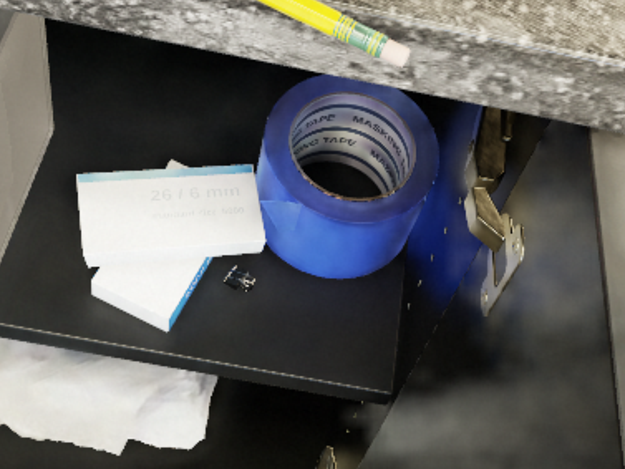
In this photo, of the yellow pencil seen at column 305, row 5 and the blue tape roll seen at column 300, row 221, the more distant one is the blue tape roll.
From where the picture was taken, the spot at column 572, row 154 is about 42.1 centimetres away.
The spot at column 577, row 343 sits 39.4 centimetres from the camera.
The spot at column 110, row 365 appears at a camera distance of 101.8 centimetres.
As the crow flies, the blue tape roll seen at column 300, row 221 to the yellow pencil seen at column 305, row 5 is 35.3 centimetres.
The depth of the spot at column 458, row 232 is 61.0 centimetres.
